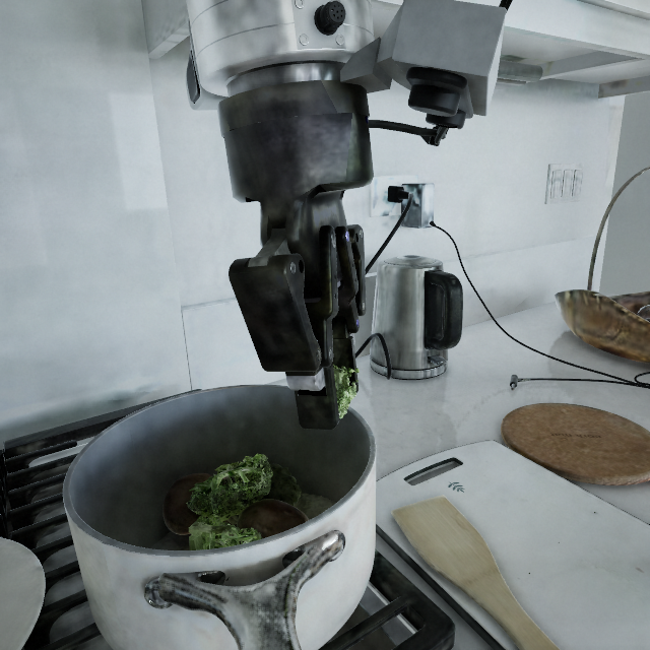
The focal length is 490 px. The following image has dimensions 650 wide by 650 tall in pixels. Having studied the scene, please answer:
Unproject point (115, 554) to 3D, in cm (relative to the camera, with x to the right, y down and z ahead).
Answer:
(-10.5, 11.4, 24.3)

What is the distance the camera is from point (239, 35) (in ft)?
0.666

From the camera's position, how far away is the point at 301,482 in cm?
43.3

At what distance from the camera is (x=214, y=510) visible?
349mm

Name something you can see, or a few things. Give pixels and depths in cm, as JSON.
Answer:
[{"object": "brown basket", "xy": [620, 323], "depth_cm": 82.9}, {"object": "large broccoli floret", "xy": [230, 502], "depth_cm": 35.0}, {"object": "hob grate", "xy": [21, 532], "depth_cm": 42.0}, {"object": "wooden spatula", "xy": [437, 518], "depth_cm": 46.1}, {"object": "round brown trivet", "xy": [523, 430], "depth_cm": 62.5}, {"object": "steel kettle", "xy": [419, 326], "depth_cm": 78.8}]

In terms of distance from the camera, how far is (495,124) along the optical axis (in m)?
1.017

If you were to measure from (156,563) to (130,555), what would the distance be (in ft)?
0.047

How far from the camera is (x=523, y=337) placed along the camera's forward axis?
0.994 meters

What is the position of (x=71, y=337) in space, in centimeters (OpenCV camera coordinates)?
(-33.1, 1.7, 63.4)

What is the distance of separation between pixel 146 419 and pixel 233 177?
0.759ft

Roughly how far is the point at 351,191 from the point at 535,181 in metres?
0.536

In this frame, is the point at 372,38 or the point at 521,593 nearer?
the point at 372,38

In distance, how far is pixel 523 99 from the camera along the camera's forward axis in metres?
1.048

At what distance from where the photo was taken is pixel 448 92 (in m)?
0.188

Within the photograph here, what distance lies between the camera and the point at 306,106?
0.700 feet

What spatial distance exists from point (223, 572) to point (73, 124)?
0.559 metres

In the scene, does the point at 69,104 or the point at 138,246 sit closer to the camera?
the point at 69,104

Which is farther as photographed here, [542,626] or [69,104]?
[69,104]
